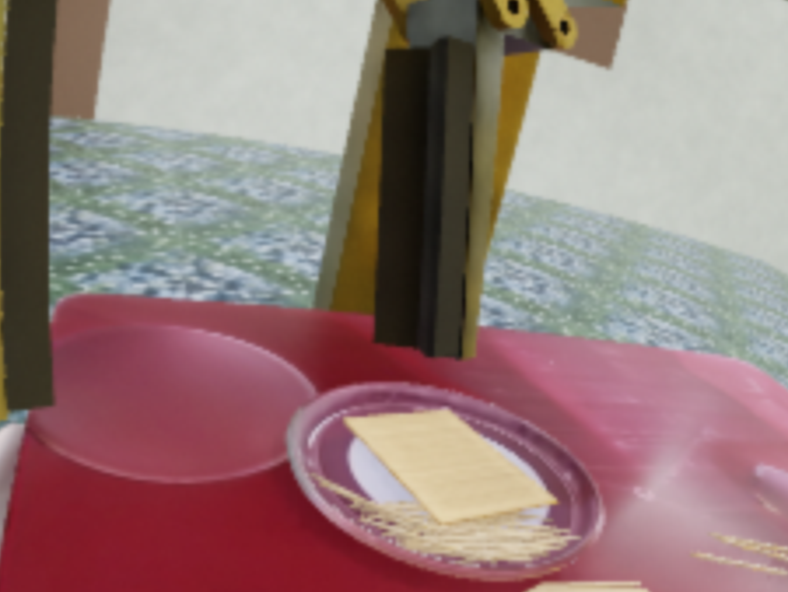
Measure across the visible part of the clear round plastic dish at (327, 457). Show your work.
Real span: about 14.3 cm
Edges: (287, 429), (598, 532)
Span in pixels = sqrt((598 - 287)^2 + (532 - 429)^2) = 328 px
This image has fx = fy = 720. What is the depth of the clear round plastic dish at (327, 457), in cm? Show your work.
Distance = focal length * real span / span in pixels = 720 * 14.3 / 328 = 31.4 cm
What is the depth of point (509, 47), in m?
0.15
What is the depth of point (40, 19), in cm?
8.7
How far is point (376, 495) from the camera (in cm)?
29.7
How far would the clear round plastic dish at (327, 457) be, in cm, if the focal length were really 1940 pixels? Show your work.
Distance = focal length * real span / span in pixels = 1940 * 14.3 / 328 = 84.6 cm
